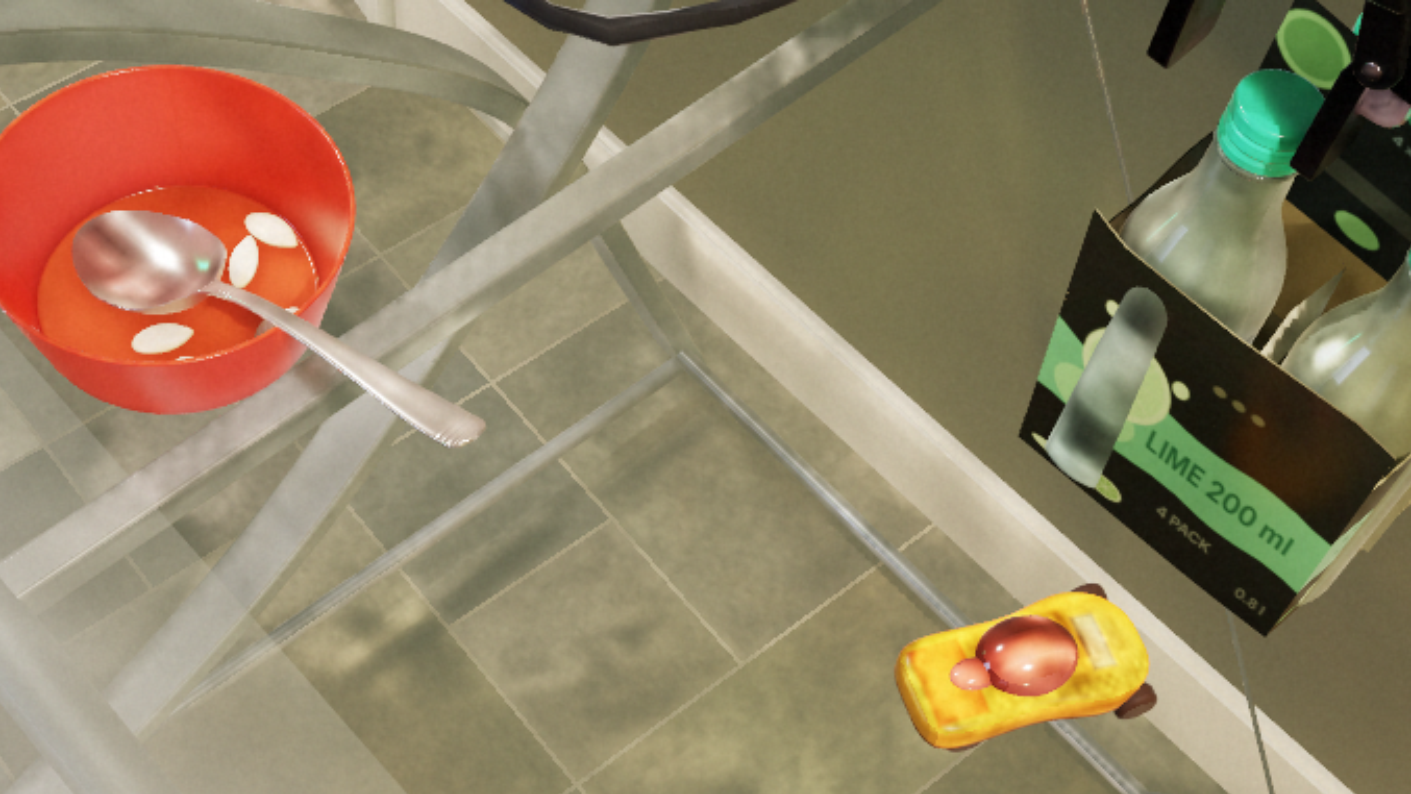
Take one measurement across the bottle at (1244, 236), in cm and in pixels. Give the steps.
Actual span ~ 4.1 cm
Edge pixels: (1173, 179), (1285, 269)
Apparent span = sqrt((1285 - 1173)**2 + (269 - 179)**2) = 144 px
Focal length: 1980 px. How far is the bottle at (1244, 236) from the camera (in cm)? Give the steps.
Distance from the camera = focal length * actual span / apparent span = 1980 * 4.1 / 144 = 56.4 cm
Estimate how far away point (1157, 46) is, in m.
0.521
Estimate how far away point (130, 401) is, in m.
0.624
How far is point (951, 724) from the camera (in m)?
0.584
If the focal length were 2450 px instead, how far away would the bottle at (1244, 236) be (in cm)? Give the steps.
Distance from the camera = focal length * actual span / apparent span = 2450 * 4.1 / 144 = 69.8 cm
